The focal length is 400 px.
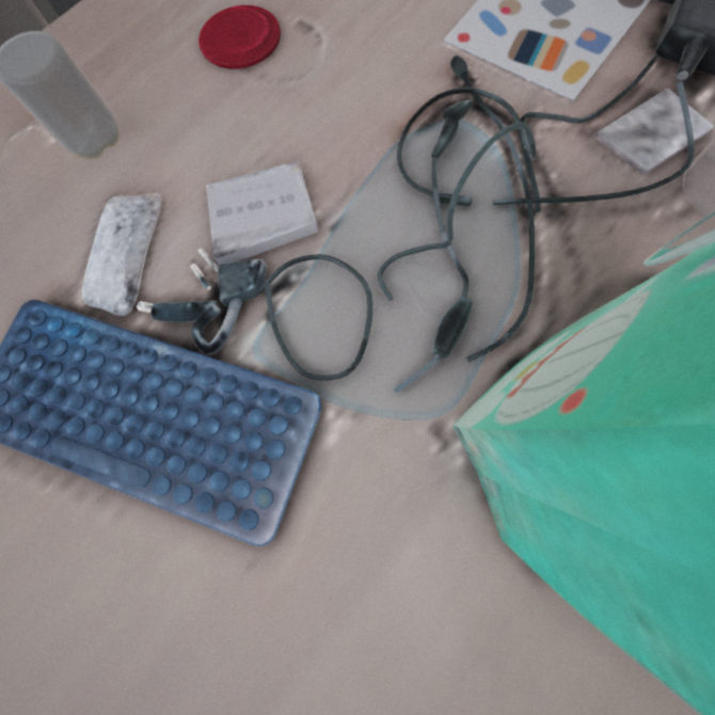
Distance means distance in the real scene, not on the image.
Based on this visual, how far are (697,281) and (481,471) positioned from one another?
0.584 ft

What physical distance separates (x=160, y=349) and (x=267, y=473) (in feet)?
0.437

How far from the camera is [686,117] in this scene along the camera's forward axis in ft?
1.192

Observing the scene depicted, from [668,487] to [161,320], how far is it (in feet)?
1.128

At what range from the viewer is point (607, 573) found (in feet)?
0.555

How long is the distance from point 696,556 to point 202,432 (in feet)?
0.940

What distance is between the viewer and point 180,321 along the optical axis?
1.103 ft

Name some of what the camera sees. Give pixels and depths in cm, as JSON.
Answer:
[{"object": "red round coaster", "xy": [250, 26], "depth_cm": 43.8}, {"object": "small black charger", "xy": [706, 9], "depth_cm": 37.4}, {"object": "blue keyboard", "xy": [249, 455], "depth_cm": 29.7}, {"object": "colourful sticker sheet", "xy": [543, 16], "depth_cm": 41.9}, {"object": "pale grey packet", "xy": [116, 259], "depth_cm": 35.5}]

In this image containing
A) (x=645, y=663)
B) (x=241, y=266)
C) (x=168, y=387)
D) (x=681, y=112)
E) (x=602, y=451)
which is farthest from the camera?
(x=681, y=112)

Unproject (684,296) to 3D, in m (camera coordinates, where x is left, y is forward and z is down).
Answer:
(-0.116, 0.143, -0.022)

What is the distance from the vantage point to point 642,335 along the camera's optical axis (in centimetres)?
15.0

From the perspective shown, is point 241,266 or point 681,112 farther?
point 681,112

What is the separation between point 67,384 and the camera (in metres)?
0.322

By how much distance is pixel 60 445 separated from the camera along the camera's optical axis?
30.8 cm

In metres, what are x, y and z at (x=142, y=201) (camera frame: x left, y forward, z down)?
(0.199, 0.375, -0.144)

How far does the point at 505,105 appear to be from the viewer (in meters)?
0.375

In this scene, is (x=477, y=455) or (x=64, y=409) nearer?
(x=477, y=455)

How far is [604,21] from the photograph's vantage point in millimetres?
412
